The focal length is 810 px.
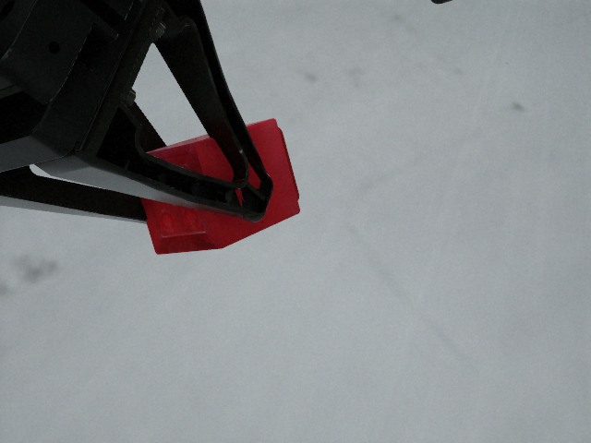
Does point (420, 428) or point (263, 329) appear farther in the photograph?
point (263, 329)

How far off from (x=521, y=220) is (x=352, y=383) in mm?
159

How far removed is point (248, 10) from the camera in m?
0.608

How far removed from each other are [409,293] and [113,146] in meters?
0.291

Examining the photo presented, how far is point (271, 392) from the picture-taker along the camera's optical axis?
0.416 metres

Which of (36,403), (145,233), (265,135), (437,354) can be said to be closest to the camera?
(265,135)

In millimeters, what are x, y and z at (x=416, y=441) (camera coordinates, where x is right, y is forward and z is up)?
(60, 405, -110)

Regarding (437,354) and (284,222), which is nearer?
(437,354)

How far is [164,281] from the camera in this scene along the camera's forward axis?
452 millimetres

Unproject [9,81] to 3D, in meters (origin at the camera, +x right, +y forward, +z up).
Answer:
(-0.055, 0.156, 0.027)

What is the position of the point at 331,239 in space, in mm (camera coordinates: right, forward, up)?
(21, 480, -11)

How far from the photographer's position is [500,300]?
1.517 feet

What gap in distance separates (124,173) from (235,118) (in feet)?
0.177

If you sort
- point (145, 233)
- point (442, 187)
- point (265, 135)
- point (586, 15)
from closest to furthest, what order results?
point (265, 135), point (145, 233), point (442, 187), point (586, 15)

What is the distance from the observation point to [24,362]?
416mm

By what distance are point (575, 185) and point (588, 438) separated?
0.573ft

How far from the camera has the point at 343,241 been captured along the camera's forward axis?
480mm

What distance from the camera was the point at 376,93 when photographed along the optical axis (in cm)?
56.2

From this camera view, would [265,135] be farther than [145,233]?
No

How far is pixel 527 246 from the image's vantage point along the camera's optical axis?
0.488 metres

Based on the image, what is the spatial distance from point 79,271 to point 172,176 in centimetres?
25.6

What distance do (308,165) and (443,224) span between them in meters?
0.092

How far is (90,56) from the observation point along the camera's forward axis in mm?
184
